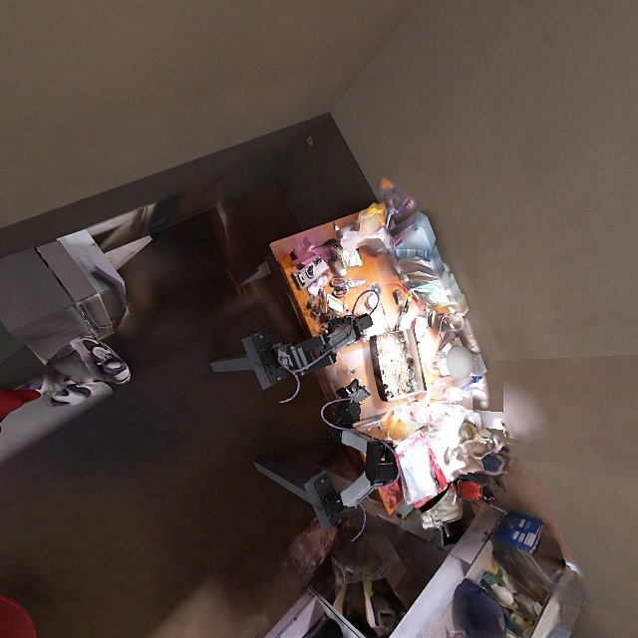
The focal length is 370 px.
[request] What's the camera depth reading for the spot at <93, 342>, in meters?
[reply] 1.67
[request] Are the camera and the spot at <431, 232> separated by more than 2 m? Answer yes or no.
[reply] No.
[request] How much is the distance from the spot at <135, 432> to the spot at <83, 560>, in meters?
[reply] 0.59
